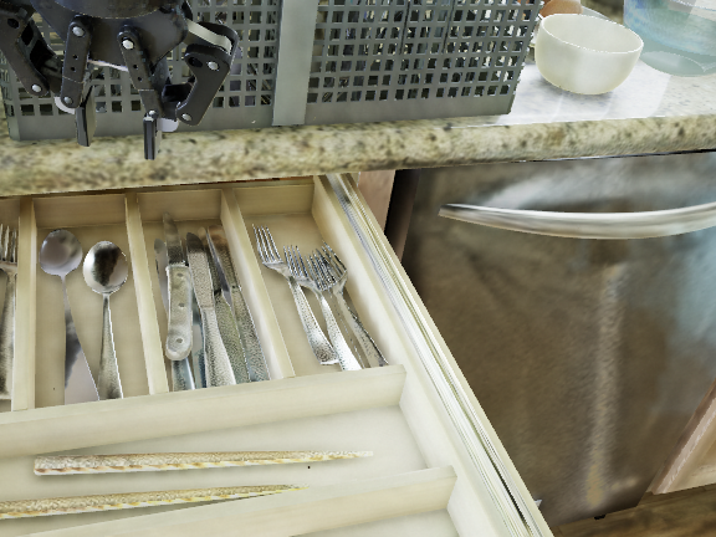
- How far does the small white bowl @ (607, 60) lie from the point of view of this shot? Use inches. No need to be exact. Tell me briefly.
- 31 inches.
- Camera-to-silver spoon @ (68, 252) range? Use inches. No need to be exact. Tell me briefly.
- About 27 inches from the camera.
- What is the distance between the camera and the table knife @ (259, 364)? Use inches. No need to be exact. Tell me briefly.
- Its depth is about 24 inches.
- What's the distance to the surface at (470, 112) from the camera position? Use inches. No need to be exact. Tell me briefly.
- The depth is 30 inches.
